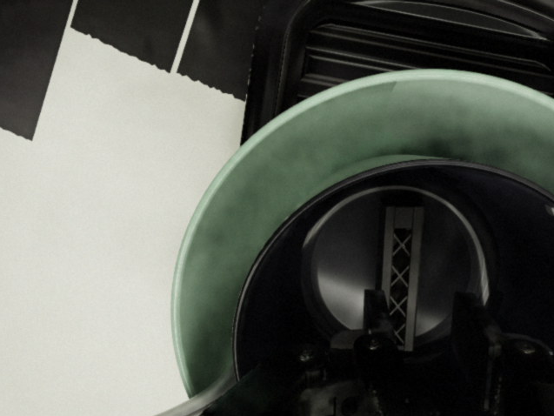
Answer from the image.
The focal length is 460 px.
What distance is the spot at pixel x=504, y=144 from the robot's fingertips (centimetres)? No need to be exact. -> 8 centimeters
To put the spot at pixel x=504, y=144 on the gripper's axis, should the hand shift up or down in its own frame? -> up
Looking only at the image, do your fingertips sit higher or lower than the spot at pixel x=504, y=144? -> lower
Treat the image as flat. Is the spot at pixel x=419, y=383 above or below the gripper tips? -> below
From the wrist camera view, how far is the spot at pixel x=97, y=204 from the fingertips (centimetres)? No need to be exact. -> 16 centimeters
